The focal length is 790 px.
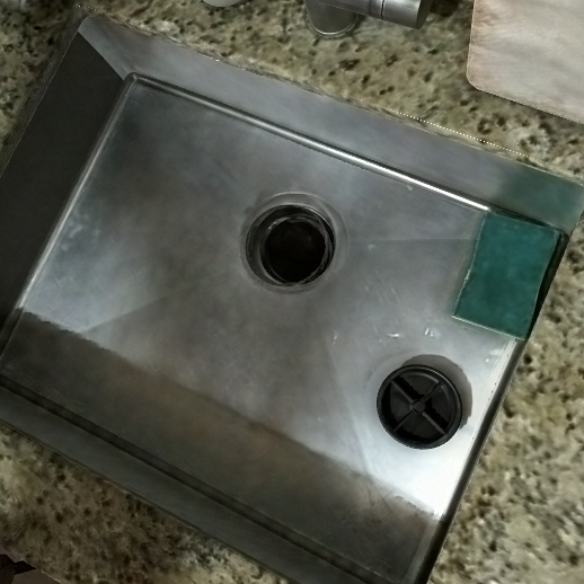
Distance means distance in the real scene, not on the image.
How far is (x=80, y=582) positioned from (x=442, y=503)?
0.34 m

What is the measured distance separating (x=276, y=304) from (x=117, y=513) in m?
0.28

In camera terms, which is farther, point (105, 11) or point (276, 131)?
point (276, 131)

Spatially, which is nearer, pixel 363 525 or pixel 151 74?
pixel 363 525

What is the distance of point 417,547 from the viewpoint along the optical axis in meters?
0.76

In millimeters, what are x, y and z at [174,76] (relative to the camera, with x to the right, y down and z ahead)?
(-132, -242, 875)

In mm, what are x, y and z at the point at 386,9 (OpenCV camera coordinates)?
(76, -229, 634)

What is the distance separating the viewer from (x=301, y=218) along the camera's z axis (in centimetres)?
89.2

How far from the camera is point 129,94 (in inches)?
36.41

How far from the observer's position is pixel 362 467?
31.17 inches

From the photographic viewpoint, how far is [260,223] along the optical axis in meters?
0.87

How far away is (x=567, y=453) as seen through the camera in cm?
61.3

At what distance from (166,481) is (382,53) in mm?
461

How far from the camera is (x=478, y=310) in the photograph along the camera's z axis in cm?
78.1

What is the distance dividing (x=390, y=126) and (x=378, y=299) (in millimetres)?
185

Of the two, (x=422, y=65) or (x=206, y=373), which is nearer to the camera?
(x=422, y=65)

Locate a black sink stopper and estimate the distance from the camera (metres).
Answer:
(423, 403), 0.766 metres

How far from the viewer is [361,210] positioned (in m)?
0.85
